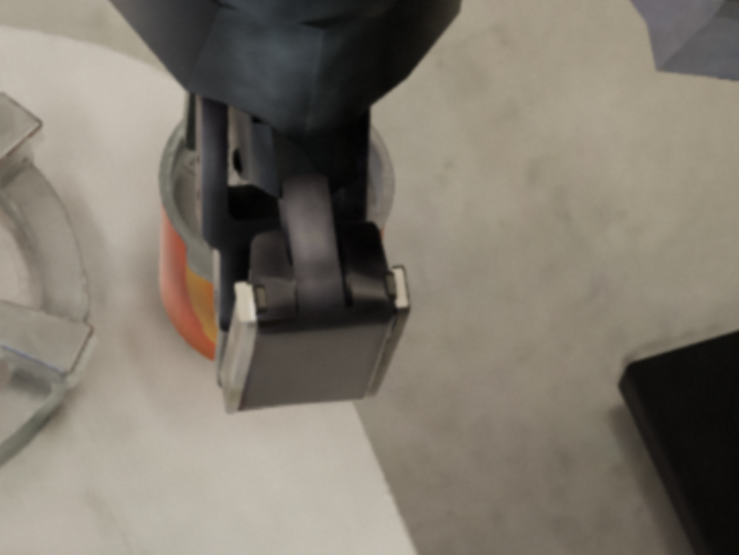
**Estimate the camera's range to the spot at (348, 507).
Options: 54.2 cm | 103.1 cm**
103.1 cm

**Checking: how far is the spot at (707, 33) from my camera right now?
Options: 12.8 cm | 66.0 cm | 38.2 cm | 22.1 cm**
66.0 cm

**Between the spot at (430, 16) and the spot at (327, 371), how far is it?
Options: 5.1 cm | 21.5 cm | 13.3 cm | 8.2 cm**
8.2 cm

